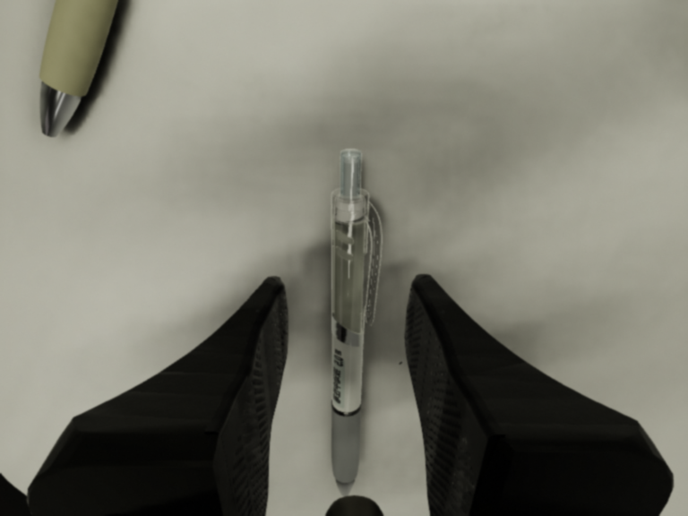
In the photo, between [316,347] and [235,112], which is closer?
[235,112]

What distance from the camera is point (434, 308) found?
0.097 metres

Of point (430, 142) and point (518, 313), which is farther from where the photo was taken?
point (518, 313)

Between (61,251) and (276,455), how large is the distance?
11.9cm

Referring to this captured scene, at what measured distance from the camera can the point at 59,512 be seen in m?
0.054

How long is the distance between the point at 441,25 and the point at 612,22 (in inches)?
1.70

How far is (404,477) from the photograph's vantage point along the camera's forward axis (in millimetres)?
195

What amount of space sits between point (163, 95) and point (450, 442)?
11.2 cm

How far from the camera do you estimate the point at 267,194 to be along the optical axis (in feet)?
0.435

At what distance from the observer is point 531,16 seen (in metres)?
0.109

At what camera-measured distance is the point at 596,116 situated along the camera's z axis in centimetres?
12.0

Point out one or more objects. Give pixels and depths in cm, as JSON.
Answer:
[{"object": "grey grip pen", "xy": [344, 315], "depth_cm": 13.9}, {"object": "beige grip pen", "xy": [57, 73], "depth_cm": 10.6}]

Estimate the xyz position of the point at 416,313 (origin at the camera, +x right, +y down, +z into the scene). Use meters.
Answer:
(0.018, 0.014, 0.108)

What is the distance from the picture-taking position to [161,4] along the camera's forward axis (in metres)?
0.109

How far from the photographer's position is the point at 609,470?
2.08 inches

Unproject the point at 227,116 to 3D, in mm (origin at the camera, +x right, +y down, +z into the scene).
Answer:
(-33, -40, 122)

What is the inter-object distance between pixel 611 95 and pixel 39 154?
0.537 ft
